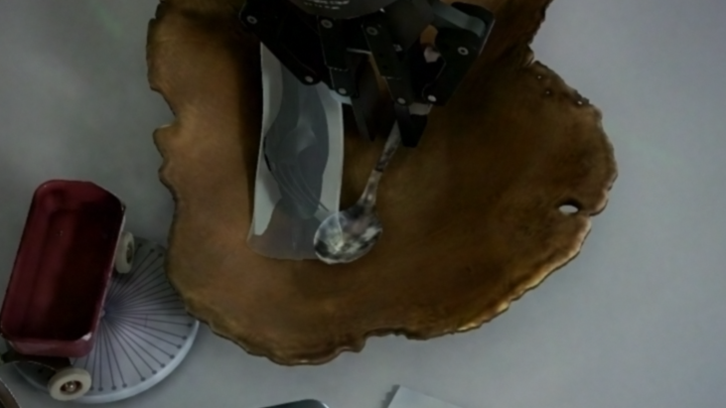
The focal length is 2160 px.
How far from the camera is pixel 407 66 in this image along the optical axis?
1115 mm

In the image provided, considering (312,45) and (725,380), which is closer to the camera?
(725,380)

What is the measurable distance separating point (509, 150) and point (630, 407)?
15.5 cm

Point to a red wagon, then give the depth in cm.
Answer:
(69, 312), 109.9 cm

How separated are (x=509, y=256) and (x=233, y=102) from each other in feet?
0.624

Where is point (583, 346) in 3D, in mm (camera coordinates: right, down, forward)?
(112, 73, 1101)

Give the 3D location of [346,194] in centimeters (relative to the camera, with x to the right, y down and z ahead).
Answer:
(-0.9, -0.5, 116.0)

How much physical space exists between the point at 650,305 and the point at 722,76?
0.159 metres

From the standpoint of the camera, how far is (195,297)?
3.563 feet

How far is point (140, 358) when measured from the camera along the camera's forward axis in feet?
3.633

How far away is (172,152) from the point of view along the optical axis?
45.03 inches

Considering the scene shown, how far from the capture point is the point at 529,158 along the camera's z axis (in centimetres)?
113.2

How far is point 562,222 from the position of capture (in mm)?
1085

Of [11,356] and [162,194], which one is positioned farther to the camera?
[162,194]

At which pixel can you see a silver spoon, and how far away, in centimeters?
(361,239), 113.5 centimeters

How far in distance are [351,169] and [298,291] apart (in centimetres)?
9.4

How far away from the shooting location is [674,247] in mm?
1133

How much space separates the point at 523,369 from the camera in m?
1.096
